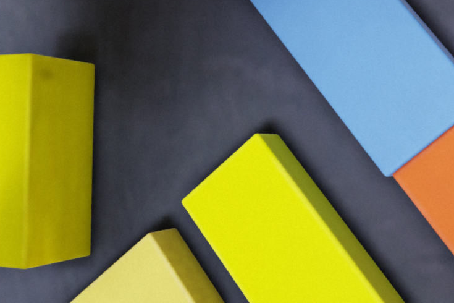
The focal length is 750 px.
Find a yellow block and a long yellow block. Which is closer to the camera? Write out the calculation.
Yellow block: pixel (55, 129), depth ≈ 20.9 cm
Long yellow block: pixel (300, 230), depth ≈ 18.1 cm
Compare the depths: 18.1 < 20.9
Closer: long yellow block
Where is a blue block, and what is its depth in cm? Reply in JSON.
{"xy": [370, 85], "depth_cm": 17.5}
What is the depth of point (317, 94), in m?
0.196
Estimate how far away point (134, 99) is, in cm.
22.0
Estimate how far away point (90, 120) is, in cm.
22.3
